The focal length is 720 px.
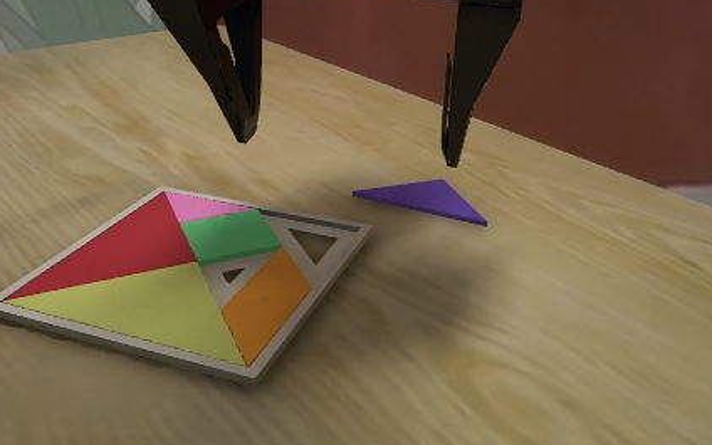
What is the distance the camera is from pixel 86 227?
377mm

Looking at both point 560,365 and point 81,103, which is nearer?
point 560,365

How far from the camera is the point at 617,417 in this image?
0.838ft

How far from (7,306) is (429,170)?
0.247 m

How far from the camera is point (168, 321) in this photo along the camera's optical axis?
0.965 feet

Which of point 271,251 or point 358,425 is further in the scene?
point 271,251

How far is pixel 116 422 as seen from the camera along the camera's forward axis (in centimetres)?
25.3

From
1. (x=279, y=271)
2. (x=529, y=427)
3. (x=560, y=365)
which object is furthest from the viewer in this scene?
(x=279, y=271)

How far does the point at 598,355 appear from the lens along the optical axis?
0.940ft

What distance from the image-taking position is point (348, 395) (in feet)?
0.870

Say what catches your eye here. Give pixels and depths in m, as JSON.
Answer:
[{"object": "white tangram board", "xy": [333, 267], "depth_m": 0.332}]

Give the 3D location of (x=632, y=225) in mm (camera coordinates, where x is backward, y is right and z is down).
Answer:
(-384, 149, 2)

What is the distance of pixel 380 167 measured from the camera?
0.450 meters

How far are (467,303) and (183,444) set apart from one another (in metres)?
0.137

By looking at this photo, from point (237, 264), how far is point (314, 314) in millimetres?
52

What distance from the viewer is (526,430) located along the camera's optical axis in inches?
9.82

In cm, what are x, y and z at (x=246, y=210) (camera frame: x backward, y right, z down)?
(-38.2, -5.8, -0.6)
